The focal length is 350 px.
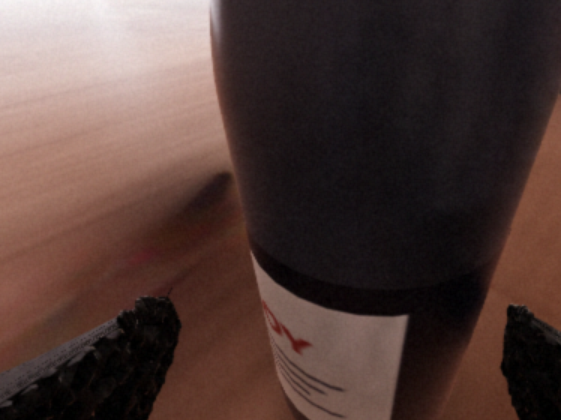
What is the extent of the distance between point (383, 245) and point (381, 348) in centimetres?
2.8

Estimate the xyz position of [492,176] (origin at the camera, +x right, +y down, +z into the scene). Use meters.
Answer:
(0.031, -0.005, 0.045)

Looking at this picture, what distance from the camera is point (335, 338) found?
70mm

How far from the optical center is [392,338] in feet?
0.21

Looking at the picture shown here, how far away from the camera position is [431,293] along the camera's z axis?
58 mm

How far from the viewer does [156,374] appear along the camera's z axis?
9.9 centimetres

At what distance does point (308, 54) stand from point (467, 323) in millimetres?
65

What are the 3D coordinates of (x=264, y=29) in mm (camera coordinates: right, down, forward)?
(-1, -22, 42)

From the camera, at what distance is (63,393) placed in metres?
0.07

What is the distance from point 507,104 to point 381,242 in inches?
1.00

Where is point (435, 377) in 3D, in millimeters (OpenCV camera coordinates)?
(38, 40, 79)

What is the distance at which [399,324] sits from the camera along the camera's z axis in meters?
0.06

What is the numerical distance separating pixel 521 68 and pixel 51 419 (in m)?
0.09

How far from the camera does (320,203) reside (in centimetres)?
5.1

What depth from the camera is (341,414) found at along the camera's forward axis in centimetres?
9.0

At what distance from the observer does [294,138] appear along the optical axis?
4.7cm

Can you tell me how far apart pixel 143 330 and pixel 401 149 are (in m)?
0.08

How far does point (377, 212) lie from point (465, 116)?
17mm
